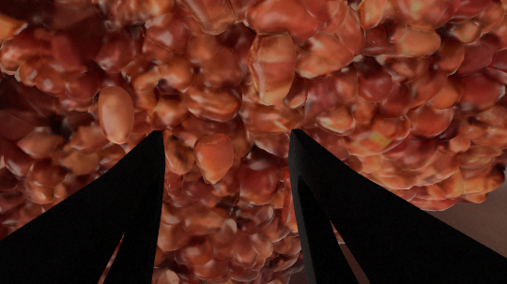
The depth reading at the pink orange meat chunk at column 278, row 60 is 6.6 in.
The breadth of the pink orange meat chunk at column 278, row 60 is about 0.9 in.
